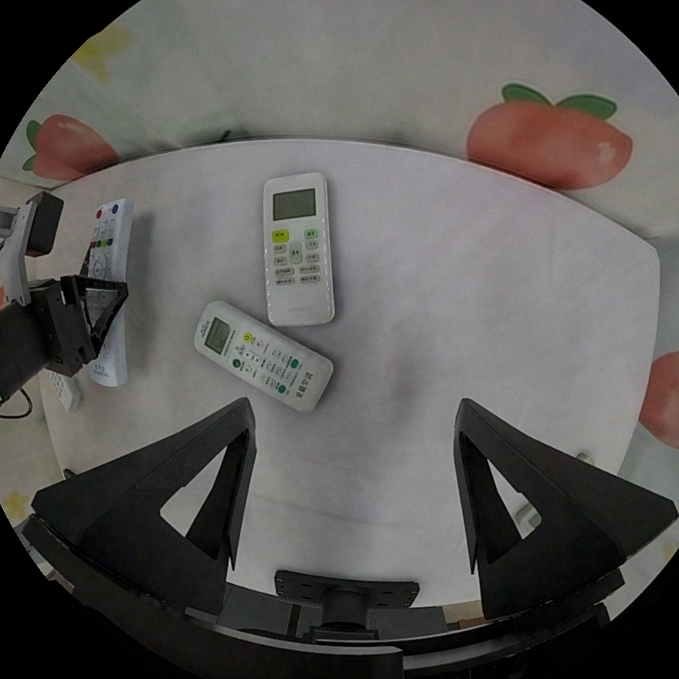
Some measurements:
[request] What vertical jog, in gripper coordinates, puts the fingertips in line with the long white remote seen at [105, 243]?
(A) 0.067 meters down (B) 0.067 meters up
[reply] B
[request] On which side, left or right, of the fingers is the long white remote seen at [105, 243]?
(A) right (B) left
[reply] B
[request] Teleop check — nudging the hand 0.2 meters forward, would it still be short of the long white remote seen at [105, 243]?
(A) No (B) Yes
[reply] A
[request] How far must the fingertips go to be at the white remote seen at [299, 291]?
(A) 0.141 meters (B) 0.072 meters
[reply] A
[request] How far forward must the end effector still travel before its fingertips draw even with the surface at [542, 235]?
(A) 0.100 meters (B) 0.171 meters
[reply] B
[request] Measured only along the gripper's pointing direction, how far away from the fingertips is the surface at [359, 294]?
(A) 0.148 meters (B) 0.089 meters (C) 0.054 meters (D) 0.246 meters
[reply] A
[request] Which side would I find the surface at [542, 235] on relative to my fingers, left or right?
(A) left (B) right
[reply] B
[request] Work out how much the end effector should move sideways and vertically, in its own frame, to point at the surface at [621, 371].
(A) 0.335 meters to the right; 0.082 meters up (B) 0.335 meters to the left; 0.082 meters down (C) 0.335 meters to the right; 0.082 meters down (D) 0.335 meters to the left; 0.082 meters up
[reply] C
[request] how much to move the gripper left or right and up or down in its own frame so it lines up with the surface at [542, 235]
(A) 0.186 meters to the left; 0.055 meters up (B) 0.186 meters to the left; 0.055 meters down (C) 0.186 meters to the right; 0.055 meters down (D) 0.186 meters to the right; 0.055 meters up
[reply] D
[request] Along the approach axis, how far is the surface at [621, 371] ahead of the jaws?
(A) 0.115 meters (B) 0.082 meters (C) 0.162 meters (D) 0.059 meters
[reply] A
